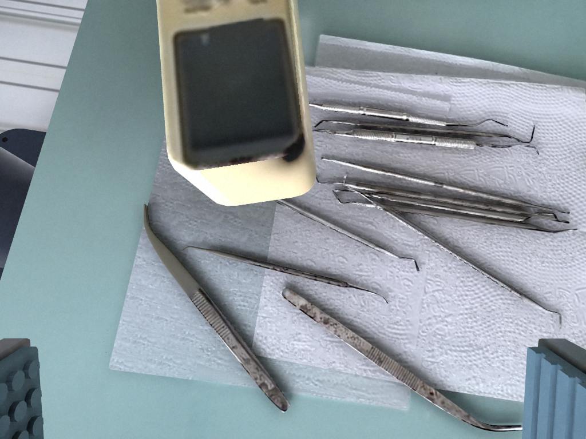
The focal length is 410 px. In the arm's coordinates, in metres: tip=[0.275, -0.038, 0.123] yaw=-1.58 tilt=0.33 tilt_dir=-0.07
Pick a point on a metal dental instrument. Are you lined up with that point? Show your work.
Metal dental instrument: at (438, 198)
Going straight down, the gripper lands at: (284, 332)
Error right in the picture ~ 0.103 m
Error up in the picture ~ 0.088 m
Picture right, in the arm's axes = (cos(yaw), sin(yaw)) = (cos(-1.58), sin(-1.58)) = (-0.009, -1.000)
Picture up, in the arm's axes = (-sin(yaw), cos(yaw)) = (1.000, -0.009)
Move = error right * picture right + error up * picture up = 0.103 * (-0.009, -1.000) + 0.088 * (1.000, -0.009) = (0.087, -0.104) m
Target = tip + move = (0.275, -0.038) + (0.087, -0.104) = (0.362, -0.142) m
Length of the move = sqrt(0.087**2 + (-0.104)**2) = 0.136 m
Lined up (within 0.02 m)? 0.136 >= 0.02, so no
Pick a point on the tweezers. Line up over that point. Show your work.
Tweezers: at (207, 312)
Going straight down, the gripper lands at: (284, 332)
Error right in the picture ~ -0.048 m
Error up in the picture ~ 0.012 m
Picture right, in the arm's axes = (cos(yaw), sin(yaw)) = (cos(-1.58), sin(-1.58)) = (-0.009, -1.000)
Picture up, in the arm's axes = (-sin(yaw), cos(yaw)) = (1.000, -0.009)
Move = error right * picture right + error up * picture up = -0.048 * (-0.009, -1.000) + 0.012 * (1.000, -0.009) = (0.012, 0.048) m
Target = tip + move = (0.275, -0.038) + (0.012, 0.048) = (0.287, 0.010) m
Length of the move = sqrt(0.012**2 + 0.048**2) = 0.049 m
Lined up already (within 0.02 m)? 0.049 >= 0.02, so no
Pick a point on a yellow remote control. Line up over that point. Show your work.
Yellow remote control: at (228, 45)
Going straight down, the gripper lands at: (284, 332)
Error right in the picture ~ -0.020 m
Error up in the picture ~ 0.099 m
Picture right, in the arm's axes = (cos(yaw), sin(yaw)) = (cos(-1.58), sin(-1.58)) = (-0.009, -1.000)
Picture up, in the arm's axes = (-sin(yaw), cos(yaw)) = (1.000, -0.009)
Move = error right * picture right + error up * picture up = -0.020 * (-0.009, -1.000) + 0.099 * (1.000, -0.009) = (0.099, 0.019) m
Target = tip + move = (0.275, -0.038) + (0.099, 0.019) = (0.374, -0.019) m
Length of the move = sqrt(0.099**2 + 0.019**2) = 0.101 m
Lined up already (within 0.02 m)? 0.101 >= 0.02, so no
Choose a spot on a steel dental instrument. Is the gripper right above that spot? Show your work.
Steel dental instrument: at (383, 136)
Going straight down, the gripper lands at: (284, 332)
Error right in the picture ~ 0.068 m
Error up in the picture ~ 0.132 m
Picture right, in the arm's axes = (cos(yaw), sin(yaw)) = (cos(-1.58), sin(-1.58)) = (-0.009, -1.000)
Picture up, in the arm's axes = (-sin(yaw), cos(yaw)) = (1.000, -0.009)
Move = error right * picture right + error up * picture up = 0.068 * (-0.009, -1.000) + 0.132 * (1.000, -0.009) = (0.131, -0.069) m
Target = tip + move = (0.275, -0.038) + (0.131, -0.069) = (0.406, -0.107) m
Length of the move = sqrt(0.131**2 + (-0.069)**2) = 0.148 m
Lined up (within 0.02 m)? 0.148 >= 0.02, so no
